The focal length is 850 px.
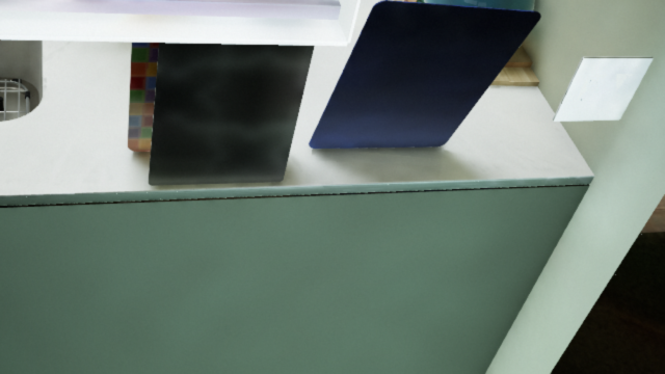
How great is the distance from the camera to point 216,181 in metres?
1.207

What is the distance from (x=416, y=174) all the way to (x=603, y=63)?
31.4cm

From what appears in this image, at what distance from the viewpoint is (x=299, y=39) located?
90.6 centimetres

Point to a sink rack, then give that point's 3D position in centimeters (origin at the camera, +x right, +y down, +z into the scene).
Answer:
[27,109], at (-56.0, -14.2, 156.9)

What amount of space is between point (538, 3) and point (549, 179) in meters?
0.359

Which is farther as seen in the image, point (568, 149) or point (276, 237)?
point (568, 149)

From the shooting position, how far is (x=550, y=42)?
150.4 cm

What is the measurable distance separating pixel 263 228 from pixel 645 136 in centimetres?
58.5

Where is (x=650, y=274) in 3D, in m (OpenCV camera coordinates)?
(0.961, 0.265, 2.579)

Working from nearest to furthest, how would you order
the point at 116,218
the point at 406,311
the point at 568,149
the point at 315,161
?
the point at 116,218, the point at 315,161, the point at 568,149, the point at 406,311

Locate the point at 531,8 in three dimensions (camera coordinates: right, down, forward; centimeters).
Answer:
(35.6, -31.9, 153.1)

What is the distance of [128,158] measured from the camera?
1.215 metres

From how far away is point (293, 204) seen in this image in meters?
1.264

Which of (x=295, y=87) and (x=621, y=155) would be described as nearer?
(x=295, y=87)

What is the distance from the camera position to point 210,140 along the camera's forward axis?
1.148 meters

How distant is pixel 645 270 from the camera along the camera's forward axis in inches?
101.90

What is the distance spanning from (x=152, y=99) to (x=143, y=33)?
0.894ft

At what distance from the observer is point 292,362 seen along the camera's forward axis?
1567 mm
